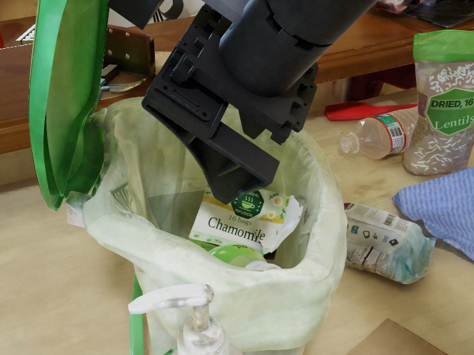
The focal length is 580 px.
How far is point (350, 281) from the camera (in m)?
0.671
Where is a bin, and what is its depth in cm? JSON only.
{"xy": [76, 166], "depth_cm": 46.7}
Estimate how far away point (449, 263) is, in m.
0.690
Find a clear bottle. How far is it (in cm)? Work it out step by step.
Location: (388, 126)
Edges: (376, 115), (386, 155)
Apparent size = sqrt((386 - 376)**2 + (155 - 115)**2) = 41 px
Actual size ~ 6.5 cm
Depth = focal length * actual size / apparent size = 580 * 6.5 / 41 = 92.0 cm
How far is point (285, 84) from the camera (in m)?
0.373
